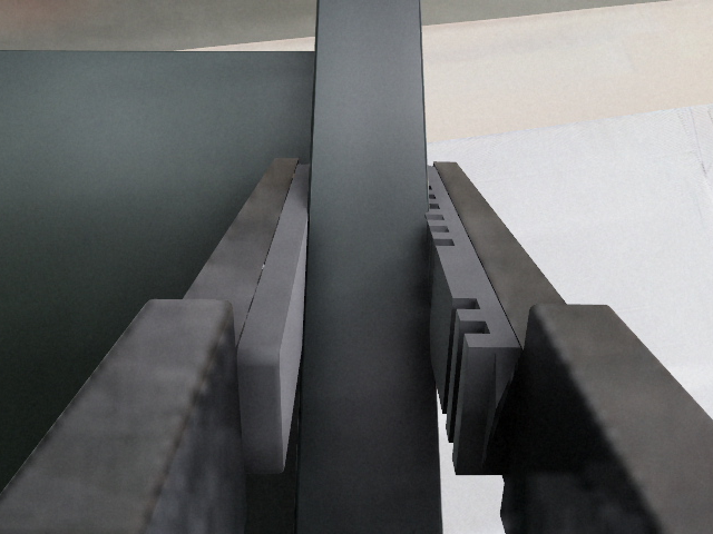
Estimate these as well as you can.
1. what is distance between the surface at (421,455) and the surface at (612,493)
About 34 mm
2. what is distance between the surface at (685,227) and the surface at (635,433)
About 330 mm
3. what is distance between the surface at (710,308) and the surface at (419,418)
About 292 mm
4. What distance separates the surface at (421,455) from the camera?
About 62 mm
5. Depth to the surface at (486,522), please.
About 263 mm
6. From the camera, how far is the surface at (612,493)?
About 29 mm
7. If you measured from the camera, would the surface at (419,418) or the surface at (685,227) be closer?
The surface at (419,418)
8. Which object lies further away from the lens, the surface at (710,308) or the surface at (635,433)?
The surface at (710,308)
